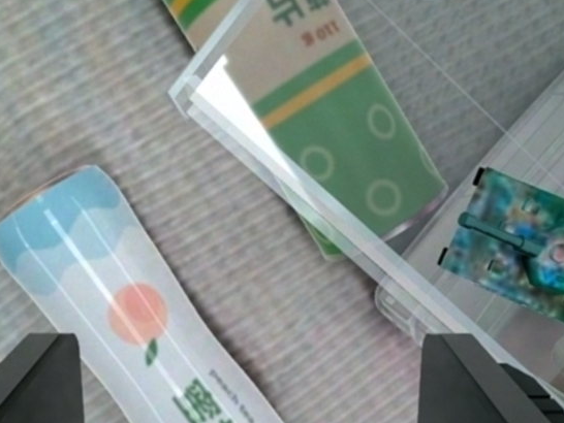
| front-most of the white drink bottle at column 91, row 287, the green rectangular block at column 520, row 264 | the green rectangular block |
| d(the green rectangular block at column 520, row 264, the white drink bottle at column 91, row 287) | 17.0 centimeters |
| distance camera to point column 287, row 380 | 33.7 centimeters |
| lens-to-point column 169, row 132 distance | 31.9 centimeters |
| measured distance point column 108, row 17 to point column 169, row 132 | 6.4 centimeters |
